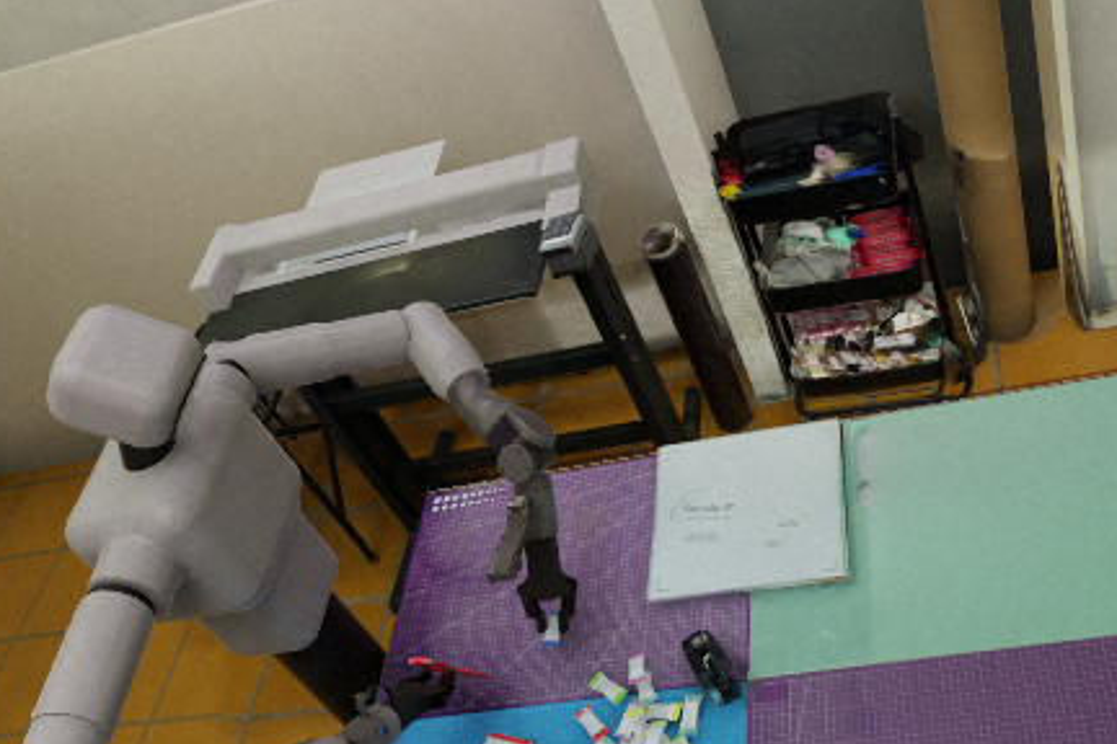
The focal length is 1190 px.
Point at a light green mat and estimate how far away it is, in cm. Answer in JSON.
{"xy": [994, 486], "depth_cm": 175.6}
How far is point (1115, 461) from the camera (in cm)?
172.1
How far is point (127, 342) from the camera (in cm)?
145.4
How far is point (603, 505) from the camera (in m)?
1.974
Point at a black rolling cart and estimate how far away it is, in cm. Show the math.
Location: (836, 226)
Endpoints: (755, 277), (930, 239)
Apparent size = sqrt((930 - 755)**2 + (277 - 239)**2) = 179 px
Actual size ~ 40.9 cm
Depth = focal length * actual size / apparent size = 1190 * 40.9 / 179 = 271.9 cm
